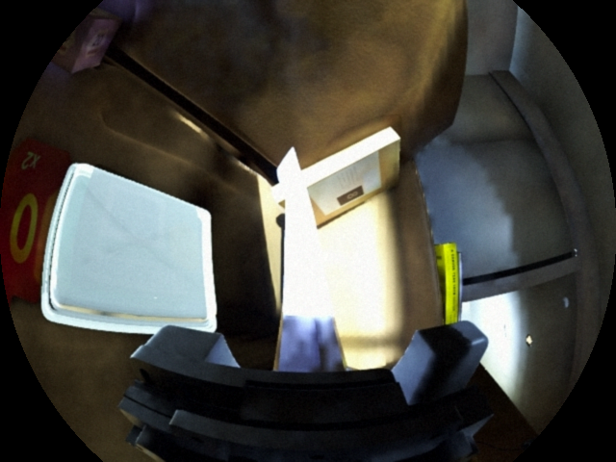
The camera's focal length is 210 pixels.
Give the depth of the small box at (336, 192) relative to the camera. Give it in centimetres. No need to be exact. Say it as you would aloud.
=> thirty-eight centimetres
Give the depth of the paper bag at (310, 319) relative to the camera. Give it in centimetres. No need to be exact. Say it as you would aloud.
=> thirteen centimetres
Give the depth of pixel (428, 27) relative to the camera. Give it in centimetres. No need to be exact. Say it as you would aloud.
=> fifteen centimetres
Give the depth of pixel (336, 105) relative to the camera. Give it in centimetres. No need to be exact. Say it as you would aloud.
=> twenty-four centimetres
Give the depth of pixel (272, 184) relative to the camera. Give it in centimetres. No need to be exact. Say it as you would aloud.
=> fifty centimetres
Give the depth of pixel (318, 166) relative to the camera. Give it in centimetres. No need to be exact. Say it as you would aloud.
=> thirty-three centimetres
